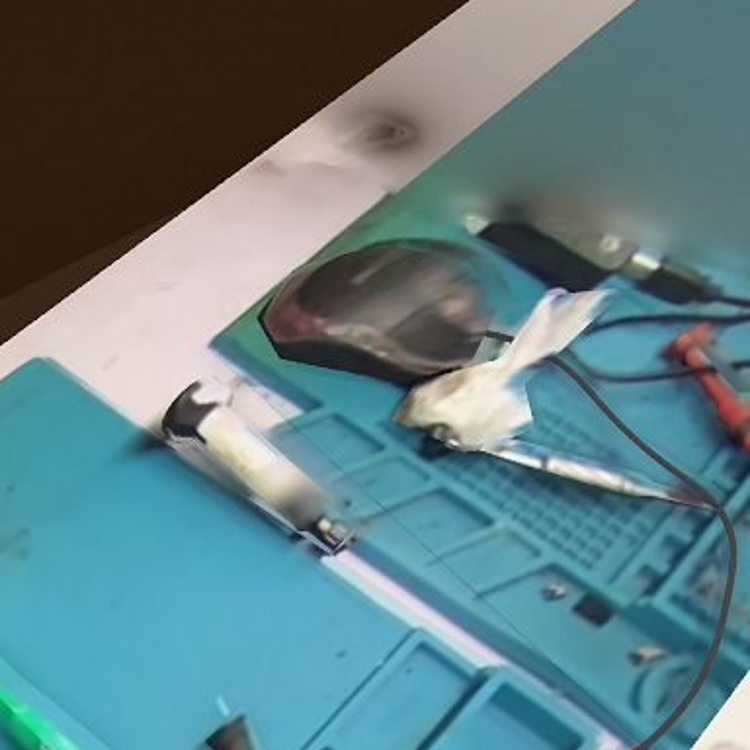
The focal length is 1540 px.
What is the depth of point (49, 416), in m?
0.674
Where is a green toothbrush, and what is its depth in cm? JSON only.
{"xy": [84, 749], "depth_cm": 57.5}
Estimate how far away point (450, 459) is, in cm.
68.8
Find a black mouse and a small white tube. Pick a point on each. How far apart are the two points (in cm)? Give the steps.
Black mouse: at (323, 321), depth ≈ 68.9 cm
Small white tube: at (276, 485), depth ≈ 65.1 cm
Gap across the image ≈ 7.4 cm
Depth gap = 68.9 - 65.1 = 3.8 cm
Straight-line distance = √(gap across the image² + depth gap²) = √(7.4² + 3.8²) = 8.3 cm
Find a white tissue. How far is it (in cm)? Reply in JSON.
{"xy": [432, 403], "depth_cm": 69.1}
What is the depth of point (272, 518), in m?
0.657
